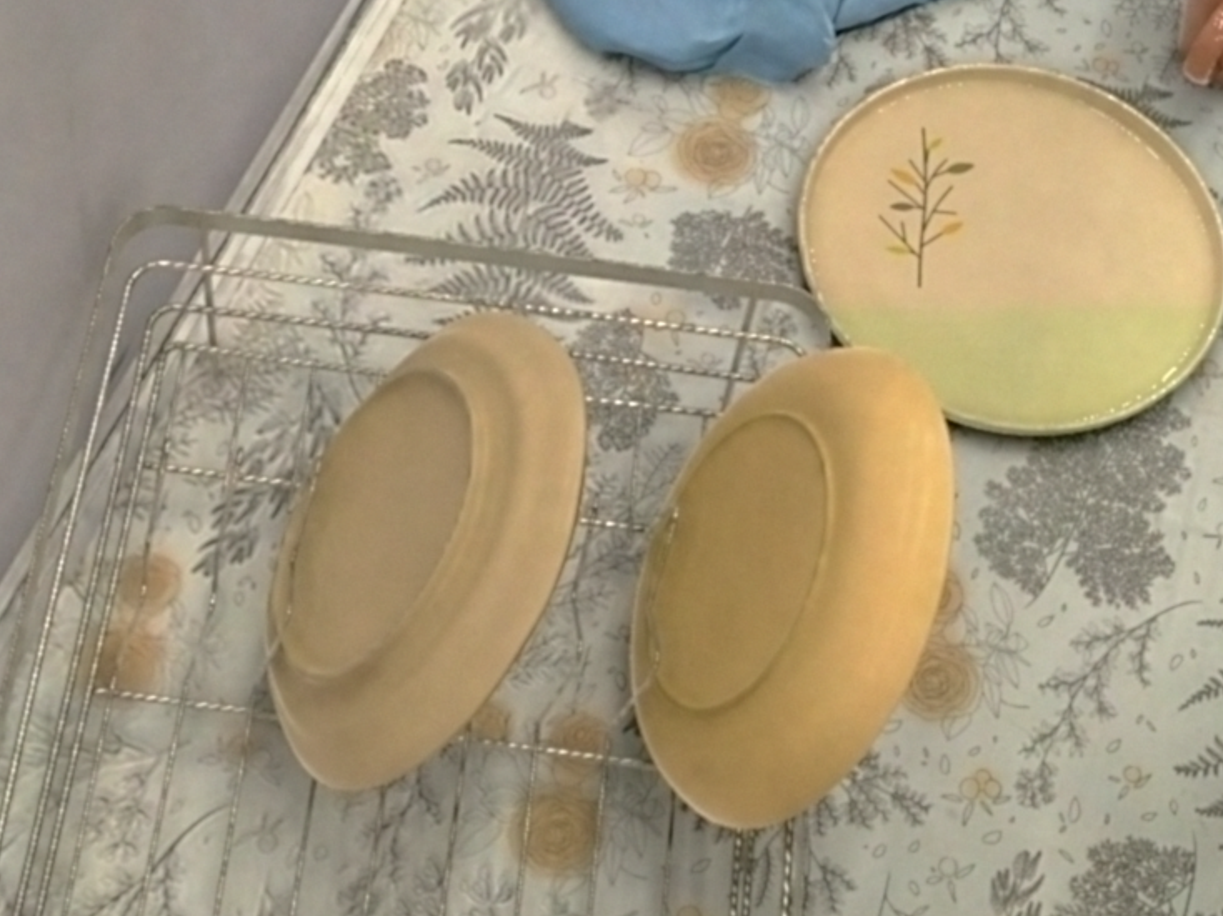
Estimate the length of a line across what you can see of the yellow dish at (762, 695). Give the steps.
Actual span ≈ 18.8 cm
Opposite edges: (765, 825), (831, 349)
Span in the image = √((831 - 765)² + (825 - 349)²) = 481 px
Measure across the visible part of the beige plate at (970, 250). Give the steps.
Actual span ≈ 20.9 cm
Opposite edges: (839, 120), (1191, 371)
Span in the image = √((1191 - 839)² + (371 - 120)²) = 432 px
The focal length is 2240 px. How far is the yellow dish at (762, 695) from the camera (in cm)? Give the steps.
Distance = focal length × actual span / span in the image = 2240 × 18.8 / 481 = 87.6 cm
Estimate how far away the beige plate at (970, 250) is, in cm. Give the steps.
Distance = focal length × actual span / span in the image = 2240 × 20.9 / 432 = 108.4 cm
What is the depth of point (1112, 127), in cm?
112.9
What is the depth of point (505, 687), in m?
0.980
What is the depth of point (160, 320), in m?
1.079
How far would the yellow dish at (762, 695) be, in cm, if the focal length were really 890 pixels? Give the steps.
Distance = focal length × actual span / span in the image = 890 × 18.8 / 481 = 34.8 cm
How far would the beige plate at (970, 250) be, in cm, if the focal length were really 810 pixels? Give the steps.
Distance = focal length × actual span / span in the image = 810 × 20.9 / 432 = 39.2 cm
